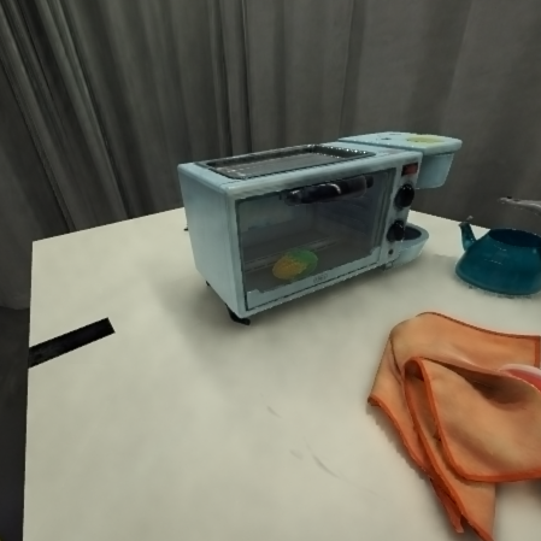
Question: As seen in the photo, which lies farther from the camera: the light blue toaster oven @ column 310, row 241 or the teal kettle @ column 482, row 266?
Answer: the teal kettle

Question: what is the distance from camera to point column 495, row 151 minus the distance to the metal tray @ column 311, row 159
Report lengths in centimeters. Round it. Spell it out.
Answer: thirty-six centimetres

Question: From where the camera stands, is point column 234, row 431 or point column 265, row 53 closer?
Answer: point column 234, row 431

